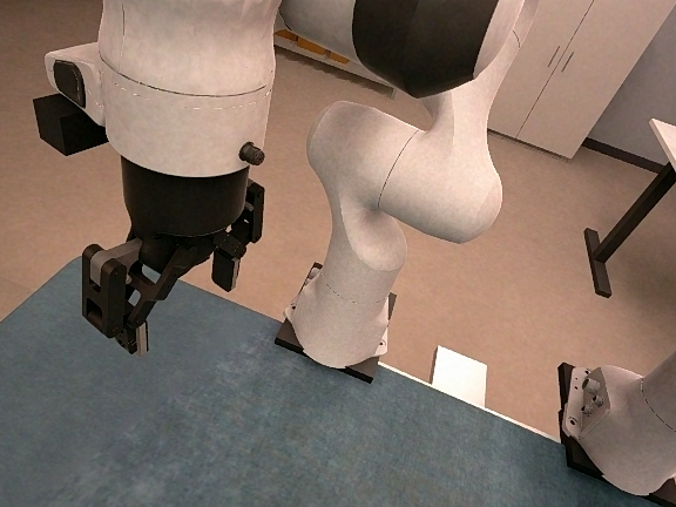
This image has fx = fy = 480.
Which is at less depth: pixel x=97, y=281 or pixel x=447, y=181?
pixel x=97, y=281
Tell me the distance from the viewpoint to pixel x=606, y=404. [mm]
760 mm
Calculate the distance from pixel x=153, y=224 to pixel x=355, y=319. [mm]
471 mm
checking depth order, pixel x=112, y=392 or pixel x=207, y=168 nearer the camera?
pixel x=207, y=168
Can you tell how far pixel x=153, y=224 is from the camera? [mm]
277 mm
How far off is pixel x=355, y=319 from whoever took this picture? [mm]
714 mm
